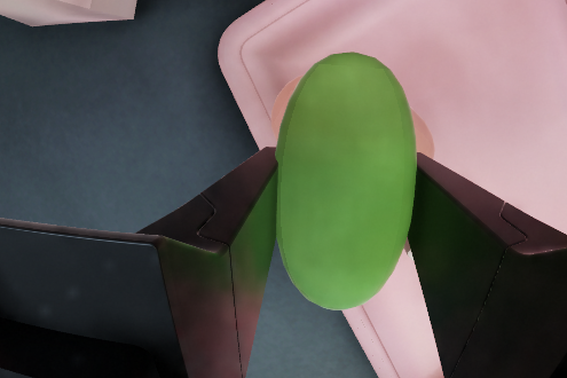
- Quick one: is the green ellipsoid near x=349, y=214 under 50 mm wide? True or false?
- True
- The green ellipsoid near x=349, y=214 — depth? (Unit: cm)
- Around 8.8 cm
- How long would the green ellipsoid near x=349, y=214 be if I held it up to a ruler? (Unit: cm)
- Around 5.9 cm
